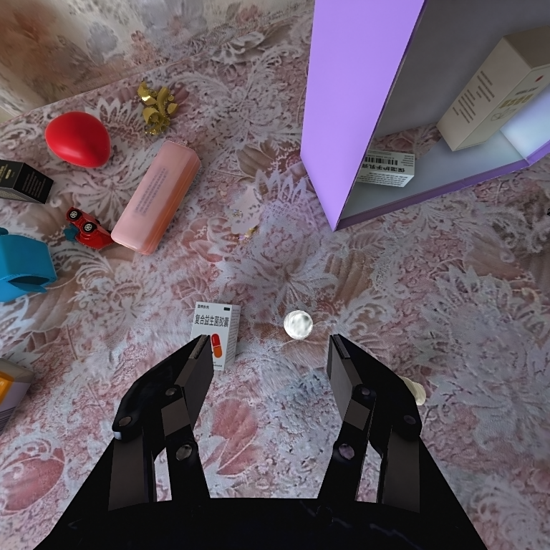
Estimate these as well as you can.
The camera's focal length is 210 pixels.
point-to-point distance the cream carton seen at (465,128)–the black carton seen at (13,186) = 58 centimeters
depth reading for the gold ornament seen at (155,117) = 30 centimeters
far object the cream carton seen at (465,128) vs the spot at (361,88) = The cream carton seen at (465,128)
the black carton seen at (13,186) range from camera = 26 centimeters
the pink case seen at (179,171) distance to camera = 27 centimeters
